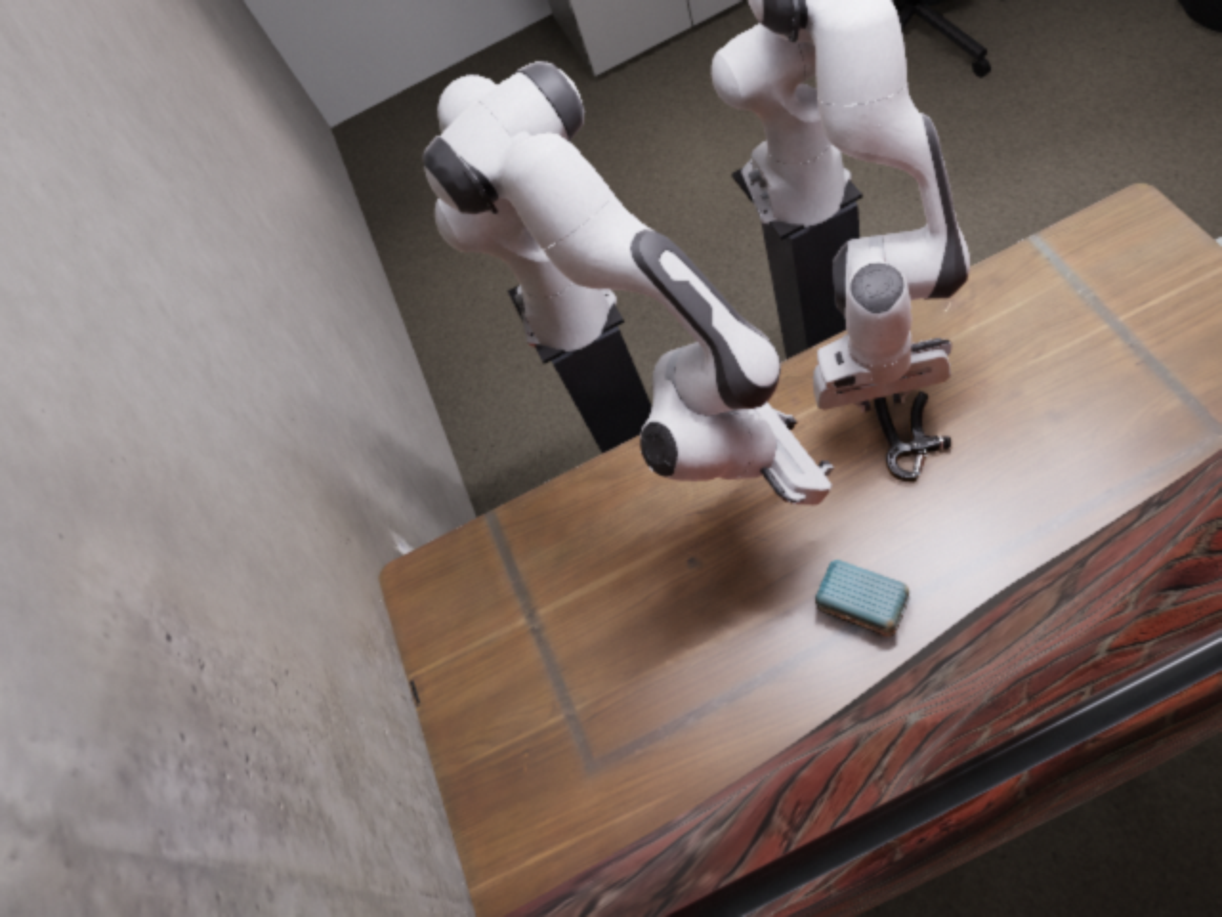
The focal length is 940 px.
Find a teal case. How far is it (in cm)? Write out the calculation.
Pixel: (860, 600)
Edge pixels: (821, 582), (903, 613)
Span in pixels = sqrt((903 - 821)^2 + (613 - 582)^2) = 88 px
Actual span: about 12.1 cm
Distance from the camera = focal length * actual span / span in pixels = 940 * 12.1 / 88 = 129.2 cm
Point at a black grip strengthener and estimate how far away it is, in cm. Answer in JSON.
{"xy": [884, 419], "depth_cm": 149.4}
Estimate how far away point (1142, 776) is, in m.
1.945
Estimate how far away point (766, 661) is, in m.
1.380
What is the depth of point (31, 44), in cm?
135.3
